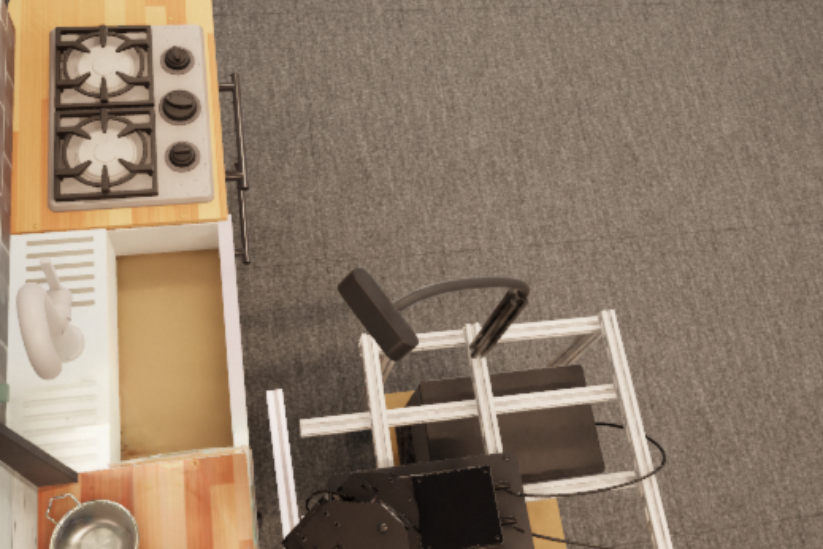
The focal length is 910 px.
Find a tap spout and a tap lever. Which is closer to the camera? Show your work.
Tap spout: pixel (40, 348), depth ≈ 92.3 cm
Tap lever: pixel (64, 297), depth ≈ 110.6 cm
Comparison: 92.3 < 110.6
Answer: tap spout
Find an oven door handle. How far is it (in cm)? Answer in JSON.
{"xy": [232, 86], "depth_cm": 138.9}
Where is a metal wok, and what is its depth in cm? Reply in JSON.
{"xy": [78, 532], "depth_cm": 105.0}
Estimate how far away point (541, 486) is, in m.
1.179
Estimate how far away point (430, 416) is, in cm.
119.4
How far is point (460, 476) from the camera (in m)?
1.052
